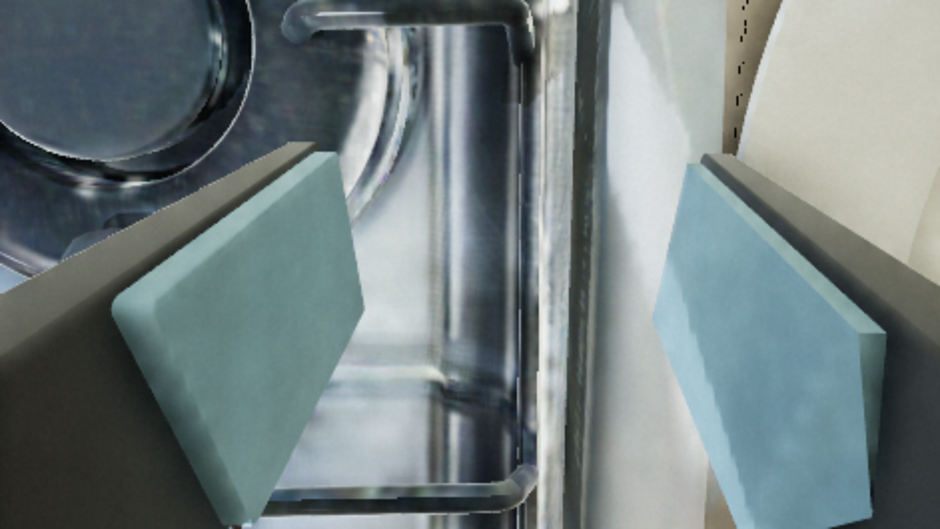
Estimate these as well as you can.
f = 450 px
(1) Given the gripper's current pointing direction, how far ahead of the fingertips is the grate at 304,12?
A. 5.7 centimeters
B. 8.3 centimeters
Solution: A.
(2) Check whether point 793,10 sits less than 4 centimeters away from the jaw tips.
A. Yes
B. No
Solution: B.
(3) Distance between end-effector fingertips and point 466,362?
A. 2.1 centimeters
B. 18.3 centimeters
C. 8.9 centimeters
D. 4.3 centimeters
Solution: C.
